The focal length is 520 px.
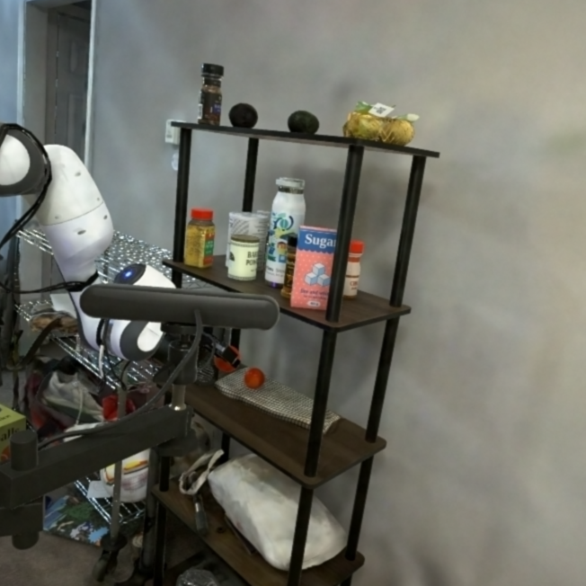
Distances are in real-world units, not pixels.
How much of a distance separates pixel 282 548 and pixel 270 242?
0.746m

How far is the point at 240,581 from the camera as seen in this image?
169.3 centimetres

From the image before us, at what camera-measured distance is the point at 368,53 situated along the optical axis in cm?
134.9

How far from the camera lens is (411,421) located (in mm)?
1348

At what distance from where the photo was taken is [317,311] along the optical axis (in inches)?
42.66

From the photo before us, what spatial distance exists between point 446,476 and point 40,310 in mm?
1548

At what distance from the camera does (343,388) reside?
1.495 metres

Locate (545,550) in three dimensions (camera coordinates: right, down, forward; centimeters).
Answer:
(55.3, 56.5, 113.5)

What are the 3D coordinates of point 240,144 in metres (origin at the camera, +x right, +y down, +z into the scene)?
(-0.174, -0.491, 1.719)

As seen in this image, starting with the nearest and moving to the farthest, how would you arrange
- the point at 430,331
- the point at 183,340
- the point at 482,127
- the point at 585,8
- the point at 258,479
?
the point at 183,340 < the point at 585,8 < the point at 482,127 < the point at 430,331 < the point at 258,479

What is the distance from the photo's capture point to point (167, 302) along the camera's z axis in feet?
1.469

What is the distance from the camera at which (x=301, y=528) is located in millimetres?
1140

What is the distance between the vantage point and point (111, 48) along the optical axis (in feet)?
7.284

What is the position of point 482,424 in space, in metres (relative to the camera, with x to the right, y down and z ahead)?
(0.443, 0.309, 1.214)

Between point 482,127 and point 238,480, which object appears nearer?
point 482,127

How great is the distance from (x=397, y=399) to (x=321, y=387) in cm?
39.5

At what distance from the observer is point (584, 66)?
101.1 centimetres

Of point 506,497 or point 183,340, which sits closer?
point 183,340

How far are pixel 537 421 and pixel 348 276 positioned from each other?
51.9 cm

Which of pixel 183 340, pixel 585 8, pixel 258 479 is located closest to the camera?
pixel 183 340

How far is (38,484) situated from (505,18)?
1.214 metres

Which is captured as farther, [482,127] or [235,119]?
[235,119]

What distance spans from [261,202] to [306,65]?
0.430 m
